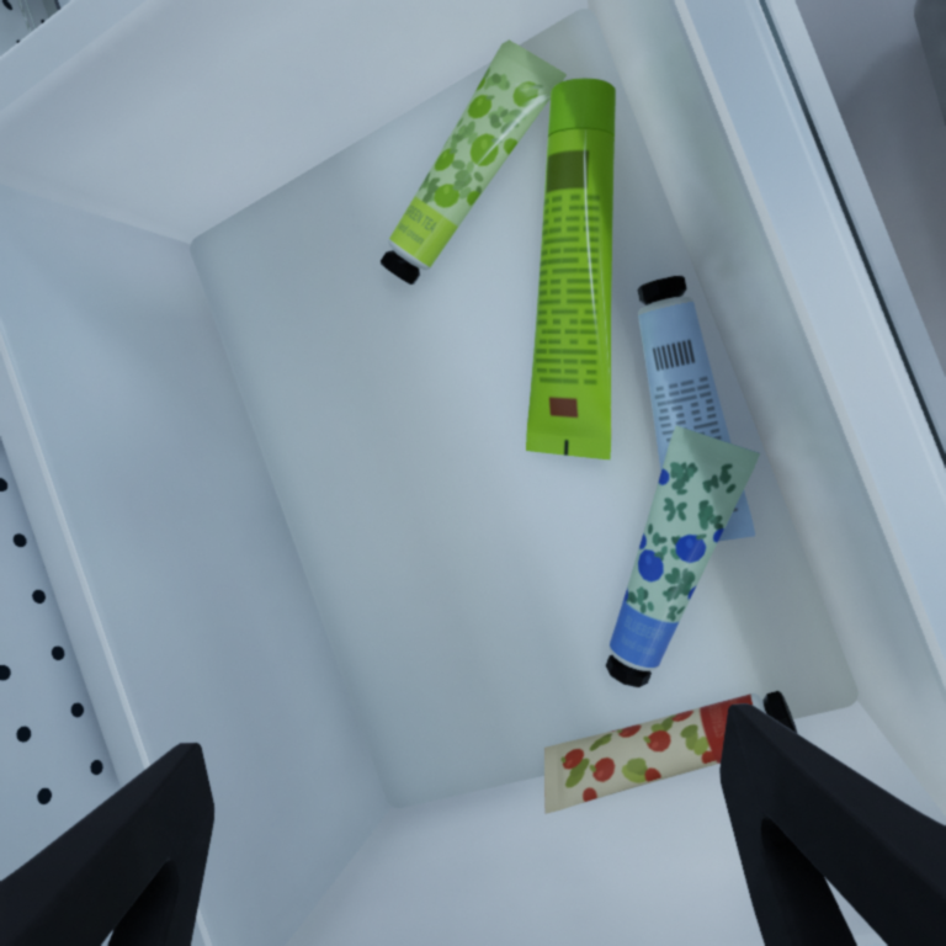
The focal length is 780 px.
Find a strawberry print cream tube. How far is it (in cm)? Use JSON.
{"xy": [573, 771], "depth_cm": 36.2}
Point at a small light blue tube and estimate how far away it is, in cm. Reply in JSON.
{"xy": [686, 393], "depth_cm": 33.0}
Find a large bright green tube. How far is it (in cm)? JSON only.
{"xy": [572, 229], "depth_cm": 33.6}
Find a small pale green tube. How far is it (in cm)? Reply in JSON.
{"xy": [435, 221], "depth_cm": 36.2}
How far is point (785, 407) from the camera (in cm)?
27.8
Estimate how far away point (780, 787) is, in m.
0.09
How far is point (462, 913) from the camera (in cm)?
31.7
